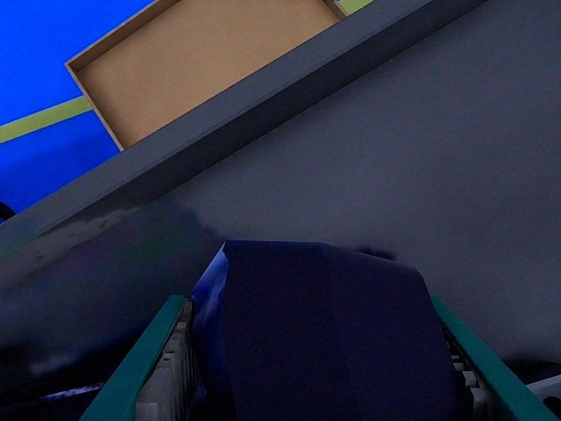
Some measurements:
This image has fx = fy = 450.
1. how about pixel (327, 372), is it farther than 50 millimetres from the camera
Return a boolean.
True
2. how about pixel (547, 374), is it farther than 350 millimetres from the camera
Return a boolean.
False
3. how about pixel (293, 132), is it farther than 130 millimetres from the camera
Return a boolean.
True
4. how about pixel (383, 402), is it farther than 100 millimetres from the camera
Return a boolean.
False
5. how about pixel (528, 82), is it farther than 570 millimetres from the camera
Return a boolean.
False
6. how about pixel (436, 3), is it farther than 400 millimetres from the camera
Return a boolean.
False
